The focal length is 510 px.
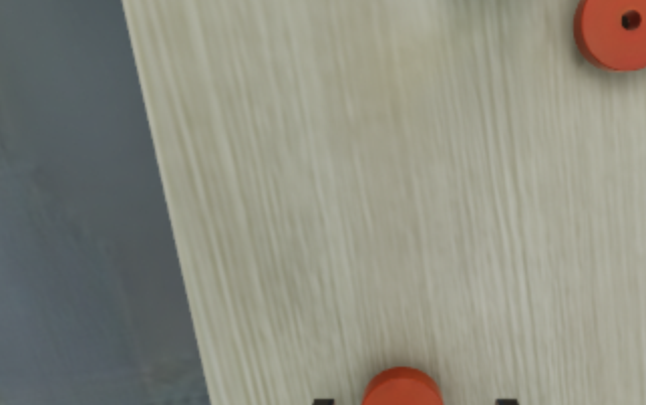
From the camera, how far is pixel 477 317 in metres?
0.209

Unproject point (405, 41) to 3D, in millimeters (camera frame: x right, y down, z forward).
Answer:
(32, -63, 191)

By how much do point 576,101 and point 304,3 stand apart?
113 mm

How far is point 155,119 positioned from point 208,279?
0.068m

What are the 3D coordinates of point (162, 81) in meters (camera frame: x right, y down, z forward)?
(-0.061, -0.048, 0.210)

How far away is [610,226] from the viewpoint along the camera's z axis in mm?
193

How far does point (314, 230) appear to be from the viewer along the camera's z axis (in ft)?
0.697

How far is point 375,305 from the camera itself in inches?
8.47

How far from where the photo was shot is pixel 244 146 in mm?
210

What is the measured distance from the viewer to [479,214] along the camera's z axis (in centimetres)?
20.0

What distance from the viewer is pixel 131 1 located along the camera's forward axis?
8.07 inches

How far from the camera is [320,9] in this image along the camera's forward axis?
194 mm

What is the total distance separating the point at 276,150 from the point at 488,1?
0.101 meters

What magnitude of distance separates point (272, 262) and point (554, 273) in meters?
0.118

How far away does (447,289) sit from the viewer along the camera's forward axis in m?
0.209

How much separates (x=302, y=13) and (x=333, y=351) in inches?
5.50

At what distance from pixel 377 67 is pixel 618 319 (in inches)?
5.76

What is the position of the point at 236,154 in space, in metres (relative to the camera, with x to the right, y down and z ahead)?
(-0.033, -0.020, 0.211)
